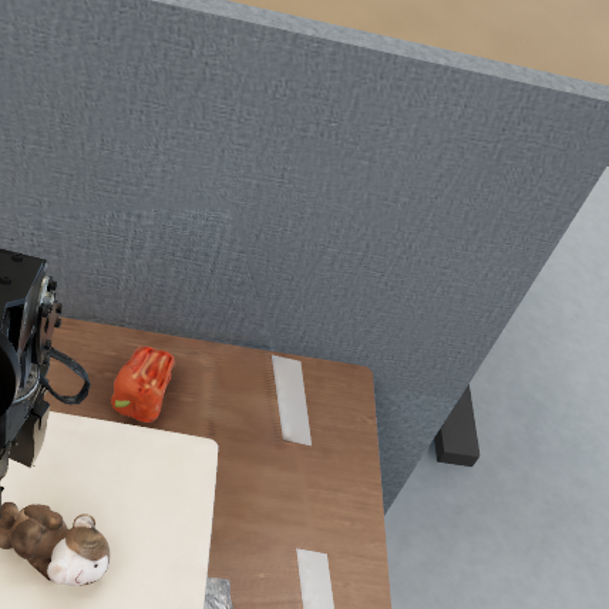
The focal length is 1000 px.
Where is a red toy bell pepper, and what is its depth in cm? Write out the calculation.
Pixel: (135, 383)
Edges: (130, 416), (152, 348)
Size in pixels = sqrt((152 - 130)**2 + (416 - 348)**2) = 71 px
Actual size ~ 6.0 cm
Depth = focal length * actual size / size in pixels = 1000 * 6.0 / 71 = 84.5 cm
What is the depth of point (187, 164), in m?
0.731
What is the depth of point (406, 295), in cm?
83.8
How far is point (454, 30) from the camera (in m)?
1.264
